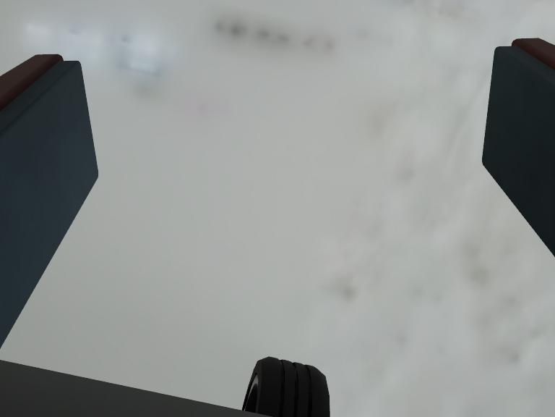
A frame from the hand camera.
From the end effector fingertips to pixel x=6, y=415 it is 21.9 cm.
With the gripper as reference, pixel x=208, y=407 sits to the left.
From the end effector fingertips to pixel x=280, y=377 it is 33.2 cm.
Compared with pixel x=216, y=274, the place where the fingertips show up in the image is higher.
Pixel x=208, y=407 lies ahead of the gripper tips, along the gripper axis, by 13.7 cm.
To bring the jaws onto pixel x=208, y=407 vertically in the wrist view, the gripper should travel 19.4 cm down.
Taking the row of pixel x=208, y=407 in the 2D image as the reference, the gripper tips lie above it.
